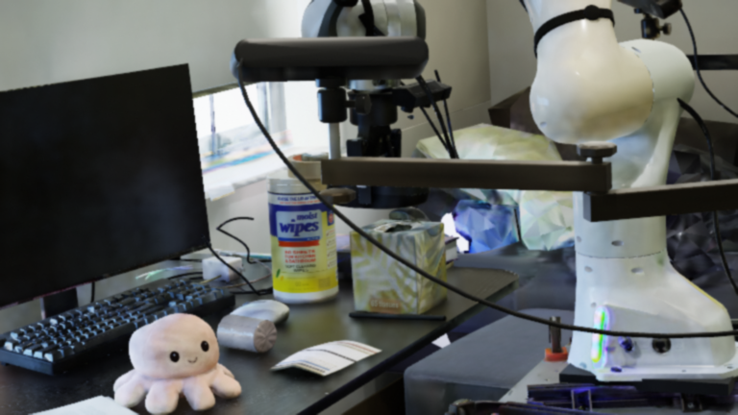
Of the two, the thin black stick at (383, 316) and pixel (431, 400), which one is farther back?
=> pixel (431, 400)
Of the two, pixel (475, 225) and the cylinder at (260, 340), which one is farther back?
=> pixel (475, 225)
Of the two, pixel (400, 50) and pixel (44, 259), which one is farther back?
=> pixel (44, 259)
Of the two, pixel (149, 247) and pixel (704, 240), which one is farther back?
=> pixel (704, 240)
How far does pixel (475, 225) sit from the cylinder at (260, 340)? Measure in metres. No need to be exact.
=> 1.9
